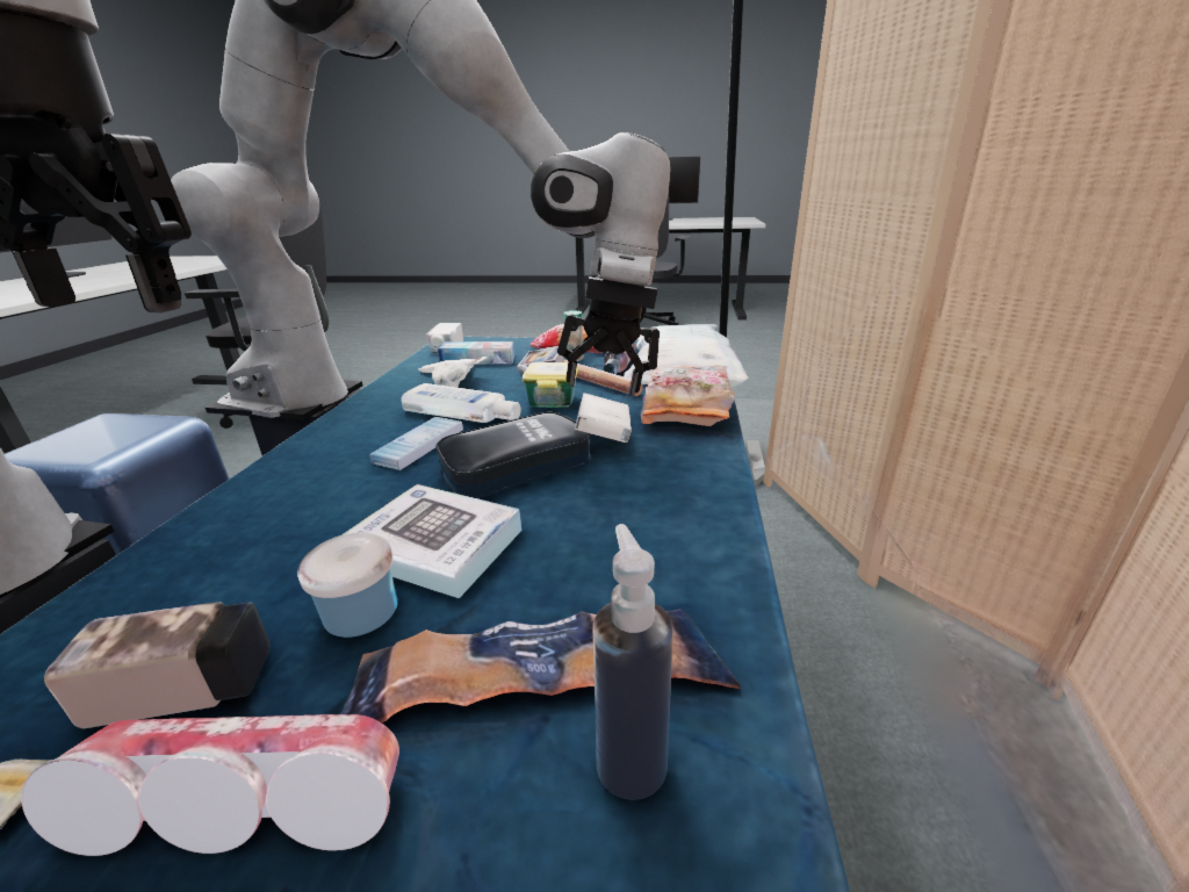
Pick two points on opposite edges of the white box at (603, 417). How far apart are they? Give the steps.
Physical size ~ 7.5 cm
Endpoints: (578, 411), (630, 424)
Apparent size = sqrt((630 - 578)**2 + (424 - 411)**2) = 54 px
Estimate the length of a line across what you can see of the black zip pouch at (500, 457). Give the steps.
Physical size ~ 20.8 cm
Endpoints: (440, 472), (590, 435)
Apparent size = sqrt((590 - 440)**2 + (472 - 435)**2) = 154 px
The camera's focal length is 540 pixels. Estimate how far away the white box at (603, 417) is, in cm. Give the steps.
Distance = focal length * physical size / apparent size = 540 * 7.5 / 54 = 75.0 cm
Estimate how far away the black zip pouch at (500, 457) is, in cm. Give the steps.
Distance = focal length * physical size / apparent size = 540 * 20.8 / 154 = 72.9 cm
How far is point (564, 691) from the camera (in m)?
0.42
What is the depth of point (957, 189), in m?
1.15
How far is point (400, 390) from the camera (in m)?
1.04
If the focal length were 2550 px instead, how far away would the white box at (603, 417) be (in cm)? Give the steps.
Distance = focal length * physical size / apparent size = 2550 * 7.5 / 54 = 354.2 cm
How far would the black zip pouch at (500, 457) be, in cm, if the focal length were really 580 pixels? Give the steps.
Distance = focal length * physical size / apparent size = 580 * 20.8 / 154 = 78.3 cm
